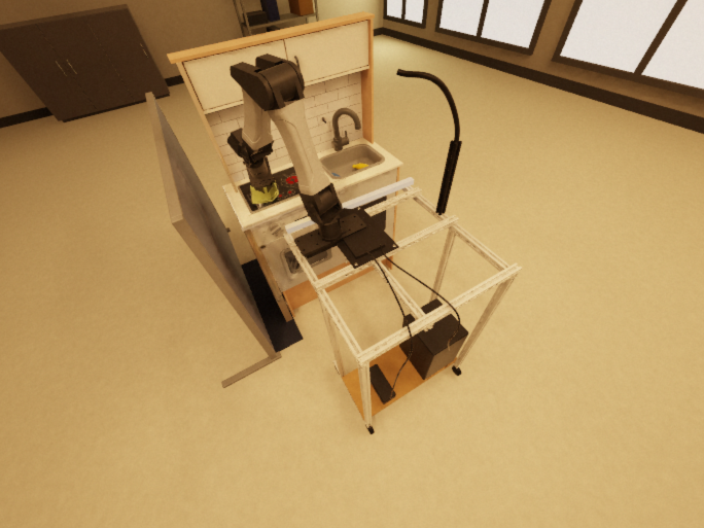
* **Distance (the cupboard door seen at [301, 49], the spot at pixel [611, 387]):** 1720mm
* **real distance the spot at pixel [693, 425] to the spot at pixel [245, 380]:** 1764mm
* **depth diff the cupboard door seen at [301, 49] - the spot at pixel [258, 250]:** -187mm
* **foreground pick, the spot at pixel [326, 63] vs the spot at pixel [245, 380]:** the spot at pixel [326, 63]
